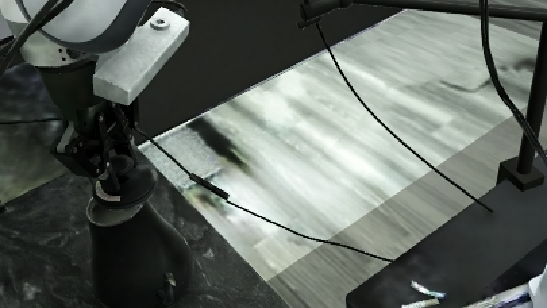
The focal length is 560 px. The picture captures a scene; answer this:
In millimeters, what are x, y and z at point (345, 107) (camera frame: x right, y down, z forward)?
(331, -215, 2580)

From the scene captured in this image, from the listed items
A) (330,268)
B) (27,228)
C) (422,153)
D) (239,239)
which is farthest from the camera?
(422,153)

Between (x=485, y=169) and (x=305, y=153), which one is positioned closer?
(x=485, y=169)

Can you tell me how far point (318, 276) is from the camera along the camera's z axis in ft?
6.110

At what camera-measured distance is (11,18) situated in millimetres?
493

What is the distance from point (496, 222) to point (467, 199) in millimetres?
1094

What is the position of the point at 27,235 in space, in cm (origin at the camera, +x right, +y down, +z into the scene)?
(-41.8, 13.9, 94.1)

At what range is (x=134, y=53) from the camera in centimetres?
51.8

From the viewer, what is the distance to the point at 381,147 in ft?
7.635

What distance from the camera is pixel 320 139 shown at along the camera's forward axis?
7.936ft

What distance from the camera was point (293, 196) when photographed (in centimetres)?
216.9

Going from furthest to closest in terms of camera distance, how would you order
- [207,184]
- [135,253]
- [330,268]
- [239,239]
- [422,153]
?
[422,153], [239,239], [330,268], [207,184], [135,253]

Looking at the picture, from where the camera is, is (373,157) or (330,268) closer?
(330,268)

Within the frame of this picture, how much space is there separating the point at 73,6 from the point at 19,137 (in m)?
0.899

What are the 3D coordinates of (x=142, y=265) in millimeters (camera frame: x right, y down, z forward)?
(-176, 150, 746)

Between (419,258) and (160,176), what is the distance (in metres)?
0.483

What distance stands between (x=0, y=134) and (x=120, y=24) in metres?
0.933

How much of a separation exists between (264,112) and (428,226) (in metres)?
0.993

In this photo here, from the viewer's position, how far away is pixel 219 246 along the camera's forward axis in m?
0.869

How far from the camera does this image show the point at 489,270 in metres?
0.922

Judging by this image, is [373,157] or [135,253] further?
[373,157]

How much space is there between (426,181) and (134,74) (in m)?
1.799

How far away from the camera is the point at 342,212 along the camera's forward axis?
2.071 m
